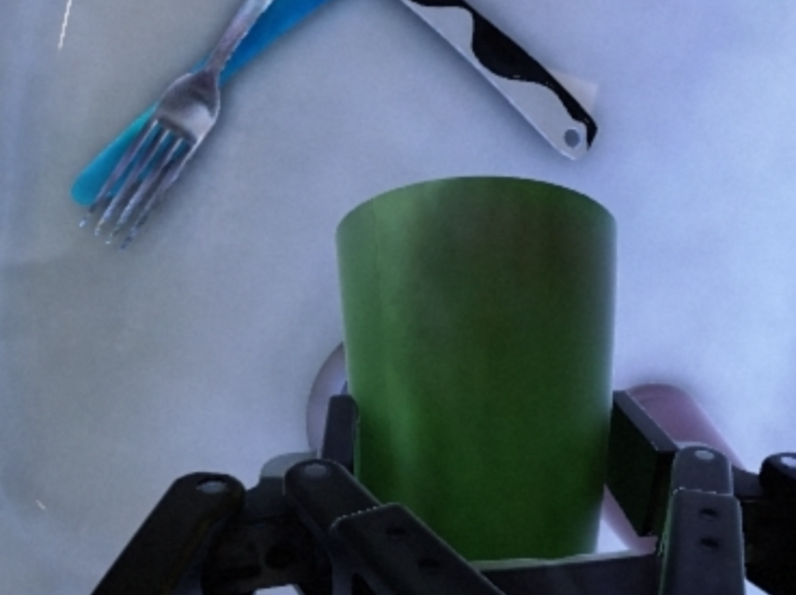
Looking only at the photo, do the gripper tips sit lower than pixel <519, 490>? No.
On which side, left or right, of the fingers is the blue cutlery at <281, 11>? Left.
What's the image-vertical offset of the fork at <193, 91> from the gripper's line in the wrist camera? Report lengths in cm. Up by 9.3 cm.
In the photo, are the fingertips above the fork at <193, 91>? No.
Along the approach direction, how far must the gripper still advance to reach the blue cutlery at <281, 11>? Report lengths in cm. 11.6 cm.
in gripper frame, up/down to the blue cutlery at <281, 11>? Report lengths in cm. Up by 12.4 cm.
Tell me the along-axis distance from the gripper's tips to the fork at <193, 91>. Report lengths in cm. 11.4 cm.
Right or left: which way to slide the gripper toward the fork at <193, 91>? Left.
